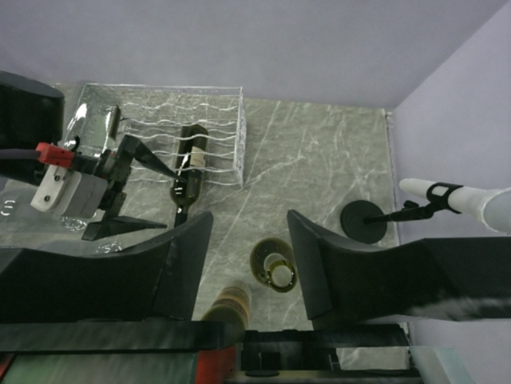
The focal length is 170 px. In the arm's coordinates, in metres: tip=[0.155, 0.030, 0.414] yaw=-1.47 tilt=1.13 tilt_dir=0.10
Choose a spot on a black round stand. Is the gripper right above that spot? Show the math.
Black round stand: at (356, 225)
Where the gripper would land: (255, 228)
Error right in the image ≈ 0.259 m
Error up in the image ≈ 0.002 m
Image right, in the arm's axes = (cos(yaw), sin(yaw)) = (cos(-1.47), sin(-1.47)) = (0.101, -0.995)
Image up, in the arm's axes = (-sin(yaw), cos(yaw)) = (0.995, 0.101)
Move = error right × image right + error up × image up = 0.259 × (0.101, -0.995) + 0.002 × (0.995, 0.101) = (0.028, -0.258) m
Goal = tip + move = (0.155, 0.030) + (0.028, -0.258) = (0.183, -0.228) m
Distance to move = √(0.028² + (-0.258)²) = 0.260 m
Lined up (within 0.02 m)? 0.260 ≥ 0.02, so no
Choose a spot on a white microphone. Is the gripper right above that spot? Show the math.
White microphone: at (487, 213)
Where the gripper would land: (255, 228)
Error right in the image ≈ 0.252 m
Error up in the image ≈ -0.004 m
Image right, in the arm's axes = (cos(yaw), sin(yaw)) = (cos(-1.47), sin(-1.47)) = (0.101, -0.995)
Image up, in the arm's axes = (-sin(yaw), cos(yaw)) = (0.995, 0.101)
Move = error right × image right + error up × image up = 0.252 × (0.101, -0.995) + (-0.004) × (0.995, 0.101) = (0.021, -0.251) m
Goal = tip + move = (0.155, 0.030) + (0.021, -0.251) = (0.176, -0.221) m
Distance to move = √(0.021² + (-0.251)²) = 0.252 m
Lined up (within 0.02 m)? 0.252 ≥ 0.02, so no
